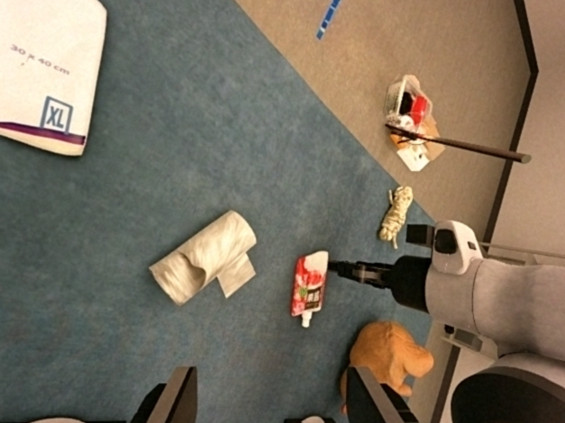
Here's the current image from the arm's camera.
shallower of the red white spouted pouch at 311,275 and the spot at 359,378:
the spot at 359,378
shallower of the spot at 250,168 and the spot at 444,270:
the spot at 444,270
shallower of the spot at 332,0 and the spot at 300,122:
the spot at 300,122
